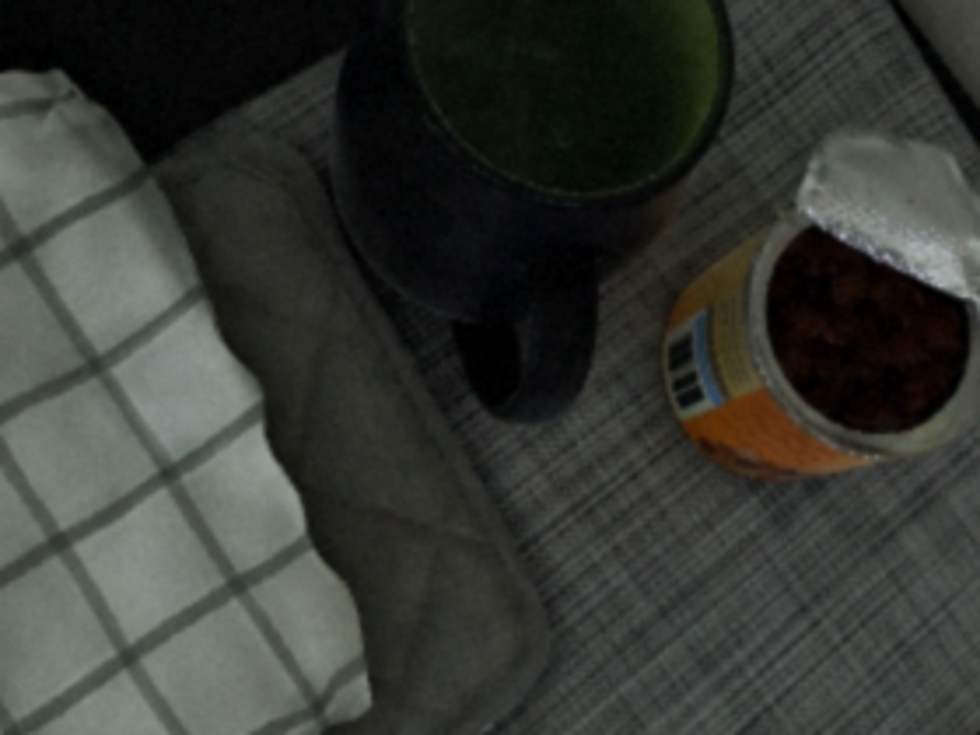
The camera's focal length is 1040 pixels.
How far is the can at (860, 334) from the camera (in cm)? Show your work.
True size ≈ 8.7 cm
Opposite edges: (753, 234), (963, 430)
Size in pixels = √((963 - 753)² + (430 - 234)²) = 287 px
Distance = focal length × true size / size in pixels = 1040 × 8.7 / 287 = 31.5 cm
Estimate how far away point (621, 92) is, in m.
0.33
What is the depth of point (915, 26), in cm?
40.9
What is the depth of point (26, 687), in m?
0.29
